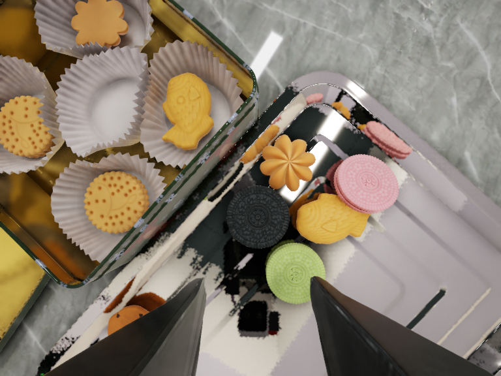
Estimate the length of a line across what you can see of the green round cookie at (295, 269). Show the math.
True size ≈ 4.4 cm
Edge pixels: (277, 296), (310, 248)
Apparent size = sqrt((310 - 277)^2 + (296 - 248)^2) = 58 px
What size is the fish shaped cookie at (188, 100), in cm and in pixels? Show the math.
True size ≈ 5.7 cm
Edge pixels: (188, 72), (188, 149)
Apparent size = 149 - 72 = 77 px
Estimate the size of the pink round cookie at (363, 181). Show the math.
True size ≈ 4.4 cm
Edge pixels: (343, 161), (389, 207)
Apparent size = sqrt((389 - 343)^2 + (207 - 161)^2) = 65 px
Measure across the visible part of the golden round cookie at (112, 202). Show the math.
True size ≈ 4.8 cm
Edge pixels: (93, 225), (135, 177)
Apparent size = sqrt((135 - 93)^2 + (225 - 177)^2) = 64 px
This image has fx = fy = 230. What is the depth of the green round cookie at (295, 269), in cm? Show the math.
Depth = focal length * true size / apparent size = 230 * 4.4 / 58 = 17.4 cm
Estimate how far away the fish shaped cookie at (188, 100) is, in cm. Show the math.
Depth = focal length * true size / apparent size = 230 * 5.7 / 77 = 17.0 cm
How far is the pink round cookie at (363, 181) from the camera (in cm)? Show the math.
Depth = focal length * true size / apparent size = 230 * 4.4 / 65 = 15.6 cm
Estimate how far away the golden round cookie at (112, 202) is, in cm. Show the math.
Depth = focal length * true size / apparent size = 230 * 4.8 / 64 = 17.2 cm
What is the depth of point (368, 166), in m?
0.17
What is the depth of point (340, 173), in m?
0.17
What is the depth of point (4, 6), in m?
0.16
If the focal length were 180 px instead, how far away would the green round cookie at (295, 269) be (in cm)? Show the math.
Depth = focal length * true size / apparent size = 180 * 4.4 / 58 = 13.7 cm
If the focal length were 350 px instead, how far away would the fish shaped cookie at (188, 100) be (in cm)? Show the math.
Depth = focal length * true size / apparent size = 350 * 5.7 / 77 = 25.9 cm
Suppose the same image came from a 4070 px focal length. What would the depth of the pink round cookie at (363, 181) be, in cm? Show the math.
Depth = focal length * true size / apparent size = 4070 * 4.4 / 65 = 275.5 cm
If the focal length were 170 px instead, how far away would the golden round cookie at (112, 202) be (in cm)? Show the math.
Depth = focal length * true size / apparent size = 170 * 4.8 / 64 = 12.8 cm
